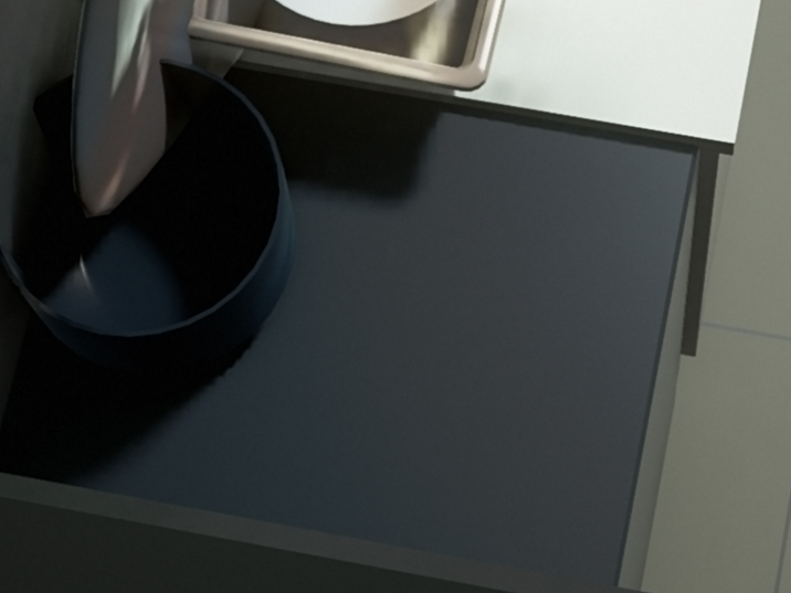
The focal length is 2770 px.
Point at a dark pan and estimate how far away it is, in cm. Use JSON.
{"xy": [222, 182], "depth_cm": 239.2}
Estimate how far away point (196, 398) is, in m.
2.340
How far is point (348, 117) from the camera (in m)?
2.417
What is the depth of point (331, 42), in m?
2.415
